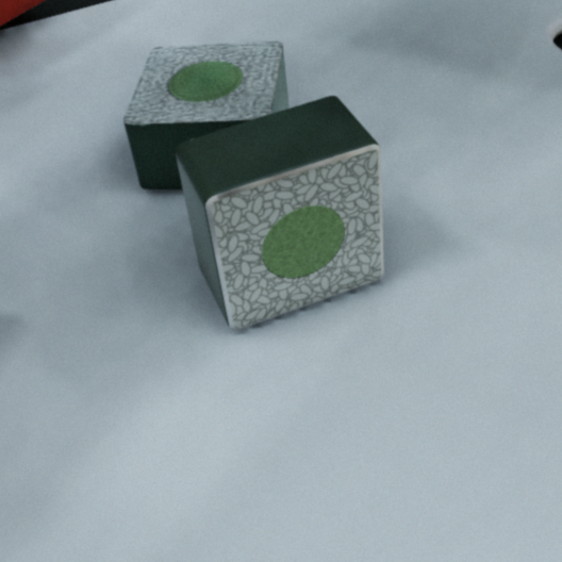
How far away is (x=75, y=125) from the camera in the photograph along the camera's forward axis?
25.8cm

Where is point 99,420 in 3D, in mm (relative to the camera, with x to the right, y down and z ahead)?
(-37, 28, 179)

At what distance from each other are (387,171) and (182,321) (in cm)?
7.0

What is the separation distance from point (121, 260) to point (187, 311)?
1.01 inches

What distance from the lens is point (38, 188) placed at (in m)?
0.24

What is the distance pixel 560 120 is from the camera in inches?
9.31

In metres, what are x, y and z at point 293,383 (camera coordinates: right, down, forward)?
(0.002, 0.021, 0.181)

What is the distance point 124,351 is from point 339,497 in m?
0.06

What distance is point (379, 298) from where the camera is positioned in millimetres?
196

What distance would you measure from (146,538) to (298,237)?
65 millimetres

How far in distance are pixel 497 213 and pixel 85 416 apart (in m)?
0.11

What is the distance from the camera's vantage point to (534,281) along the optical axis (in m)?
0.20

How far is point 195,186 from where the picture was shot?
0.17 metres

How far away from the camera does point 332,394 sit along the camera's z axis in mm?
178

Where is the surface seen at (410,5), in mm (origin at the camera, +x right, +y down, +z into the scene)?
(43, -91, 290)

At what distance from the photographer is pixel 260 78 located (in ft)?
0.73

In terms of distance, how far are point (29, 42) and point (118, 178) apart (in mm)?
91

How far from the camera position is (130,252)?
0.21 m
